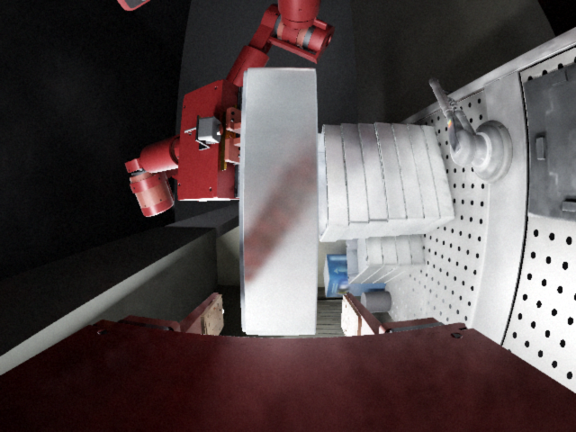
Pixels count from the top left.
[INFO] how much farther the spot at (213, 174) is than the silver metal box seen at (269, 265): 144 millimeters
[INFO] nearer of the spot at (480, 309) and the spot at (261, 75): The spot at (261, 75)
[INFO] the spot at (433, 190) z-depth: 565 millimeters
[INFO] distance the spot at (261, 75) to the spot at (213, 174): 164 millimeters
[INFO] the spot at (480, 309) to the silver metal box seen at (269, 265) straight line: 507 millimeters
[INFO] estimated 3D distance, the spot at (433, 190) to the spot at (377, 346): 586 millimeters
